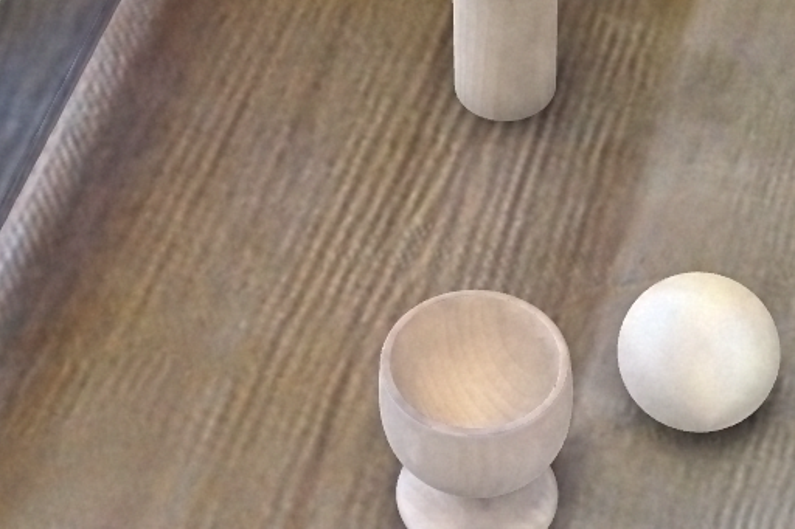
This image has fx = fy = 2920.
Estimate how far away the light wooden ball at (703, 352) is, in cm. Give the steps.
Actual size ≈ 4.1 cm
Edge pixels: (617, 352), (779, 352)
Size in pixels = 779 − 617 = 162 px
Depth = focal length × actual size ÷ size in pixels = 2920 × 4.1 ÷ 162 = 73.9 cm
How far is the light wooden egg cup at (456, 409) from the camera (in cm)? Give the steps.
Actual size ≈ 4.7 cm
Edge pixels: (380, 409), (571, 409)
Size in pixels = 571 − 380 = 191 px
Depth = focal length × actual size ÷ size in pixels = 2920 × 4.7 ÷ 191 = 71.9 cm
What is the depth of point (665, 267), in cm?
81.8
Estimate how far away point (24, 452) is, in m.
0.79
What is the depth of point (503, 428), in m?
0.71
